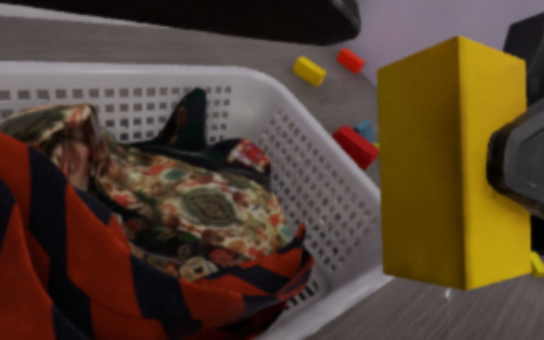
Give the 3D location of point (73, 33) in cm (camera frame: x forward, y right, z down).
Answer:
(57.6, -21.3, -15.8)

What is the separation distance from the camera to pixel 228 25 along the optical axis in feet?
0.290

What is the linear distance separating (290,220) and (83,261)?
0.835 ft

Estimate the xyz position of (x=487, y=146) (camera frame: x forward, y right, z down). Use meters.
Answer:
(0.072, 0.045, -0.005)

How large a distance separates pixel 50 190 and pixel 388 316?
0.316m

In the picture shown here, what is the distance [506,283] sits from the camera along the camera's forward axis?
1.553ft

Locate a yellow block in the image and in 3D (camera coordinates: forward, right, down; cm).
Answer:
[437,228], at (7.4, 3.5, 1.2)

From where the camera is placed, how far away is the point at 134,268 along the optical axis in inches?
7.20

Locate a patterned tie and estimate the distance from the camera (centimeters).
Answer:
(238, 149), 40.7 centimeters

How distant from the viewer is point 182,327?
0.699 feet

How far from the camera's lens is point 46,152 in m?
0.291

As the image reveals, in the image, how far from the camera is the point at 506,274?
7.2 cm

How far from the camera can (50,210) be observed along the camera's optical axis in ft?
0.642

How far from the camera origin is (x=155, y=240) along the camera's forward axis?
1.018 ft

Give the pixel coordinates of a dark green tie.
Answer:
[182, 134]
